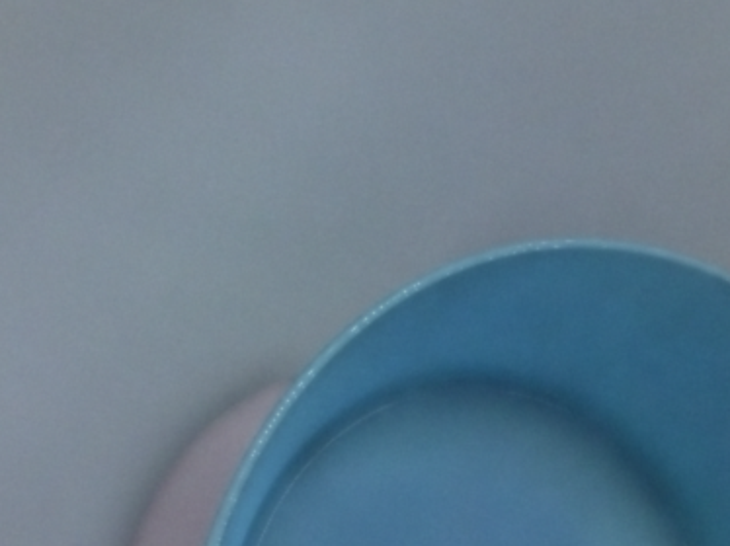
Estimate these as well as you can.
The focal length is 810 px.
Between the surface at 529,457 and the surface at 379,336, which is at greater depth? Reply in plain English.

The surface at 529,457 is the farther one.

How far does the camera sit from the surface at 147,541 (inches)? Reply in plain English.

It's about 6.7in away.

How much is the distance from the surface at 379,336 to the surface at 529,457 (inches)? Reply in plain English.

roughly 2.3in

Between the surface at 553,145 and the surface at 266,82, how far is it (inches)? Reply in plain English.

I get 3.5in.

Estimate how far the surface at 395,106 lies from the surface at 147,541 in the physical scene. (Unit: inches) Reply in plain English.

My estimate is 5.3in.

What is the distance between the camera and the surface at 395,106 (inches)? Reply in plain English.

Close to 9.2in.

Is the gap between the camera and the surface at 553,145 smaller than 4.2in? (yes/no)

no

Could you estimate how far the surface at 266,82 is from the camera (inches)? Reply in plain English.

That's 8.7in.

